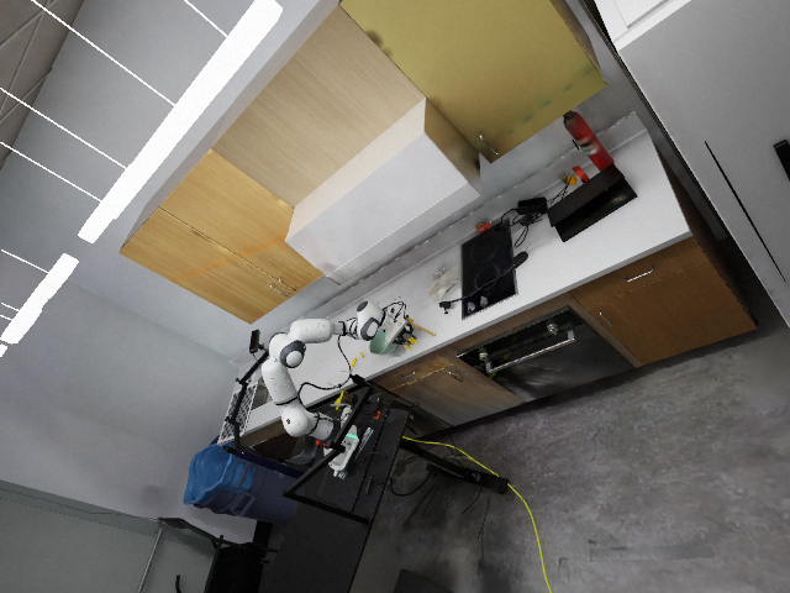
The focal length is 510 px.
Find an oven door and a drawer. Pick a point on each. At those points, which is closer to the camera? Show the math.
Oven door: pixel (564, 351), depth ≈ 236.7 cm
Drawer: pixel (654, 266), depth ≈ 192.0 cm
Comparison: 192.0 < 236.7
Closer: drawer
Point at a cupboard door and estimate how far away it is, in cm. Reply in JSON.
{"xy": [452, 402], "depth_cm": 288.2}
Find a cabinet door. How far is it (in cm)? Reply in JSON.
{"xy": [261, 230], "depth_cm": 229.1}
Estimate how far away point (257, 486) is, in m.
3.570
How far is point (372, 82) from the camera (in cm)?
170.7
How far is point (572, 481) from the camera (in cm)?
253.1
